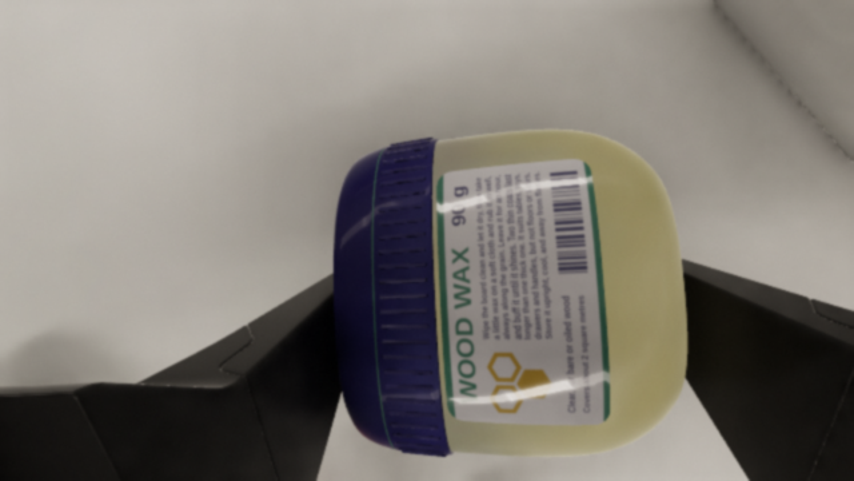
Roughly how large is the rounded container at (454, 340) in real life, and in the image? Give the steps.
True size: about 6.6 cm
Edges: (333, 293), (684, 293)
Apparent size = 684 - 333 = 351 px
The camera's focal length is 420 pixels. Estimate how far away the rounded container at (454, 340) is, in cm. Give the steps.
Distance = focal length * true size / apparent size = 420 * 6.6 / 351 = 7.9 cm
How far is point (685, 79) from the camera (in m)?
0.136
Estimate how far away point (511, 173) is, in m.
0.082
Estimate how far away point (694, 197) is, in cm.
13.4
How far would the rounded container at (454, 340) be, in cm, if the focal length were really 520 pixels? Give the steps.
Distance = focal length * true size / apparent size = 520 * 6.6 / 351 = 9.8 cm
